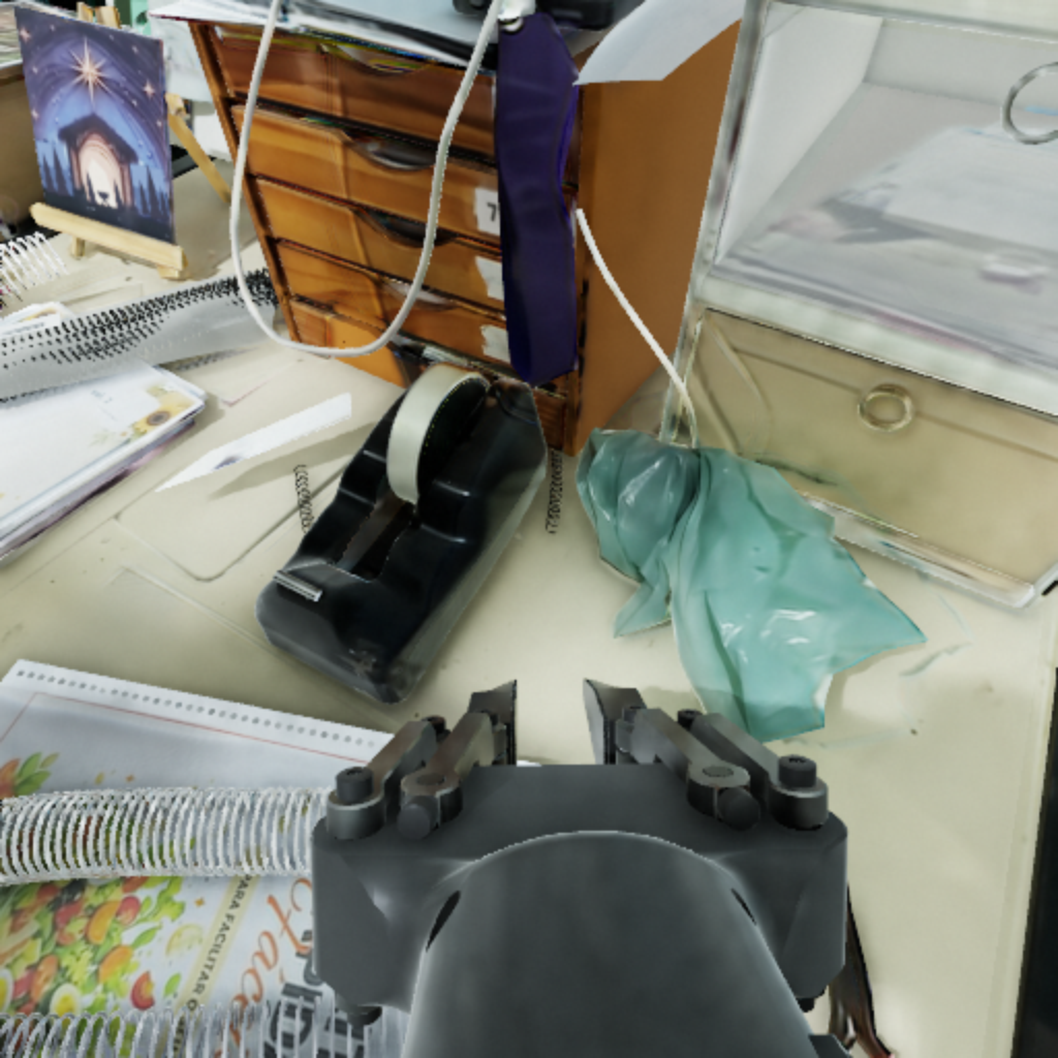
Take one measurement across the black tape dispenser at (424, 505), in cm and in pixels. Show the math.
Physical size ≈ 19.4 cm
Edge pixels: (318, 669), (508, 378)
Size in pixels = √((508 − 318)² + (669 − 378)²) = 348 px
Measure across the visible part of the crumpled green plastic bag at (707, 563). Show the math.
Physical size ≈ 18.6 cm
Edge pixels: (580, 458), (837, 671)
Size in pixels = √((837 − 580)² + (671 − 458)²) = 334 px
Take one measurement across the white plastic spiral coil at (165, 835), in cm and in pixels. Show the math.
Physical size ≈ 3.7 cm
Edge pixels: (164, 789), (167, 875)
Size in pixels = √((167 − 164)² + (875 − 789)²) = 86 px
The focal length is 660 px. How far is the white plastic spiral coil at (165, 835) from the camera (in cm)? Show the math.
Distance = focal length × physical size / size in pixels = 660 × 3.7 / 86 = 28.4 cm
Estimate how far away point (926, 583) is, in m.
0.403
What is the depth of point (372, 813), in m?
0.112
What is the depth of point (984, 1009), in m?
0.271
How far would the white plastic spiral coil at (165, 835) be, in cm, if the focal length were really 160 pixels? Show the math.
Distance = focal length × physical size / size in pixels = 160 × 3.7 / 86 = 6.9 cm
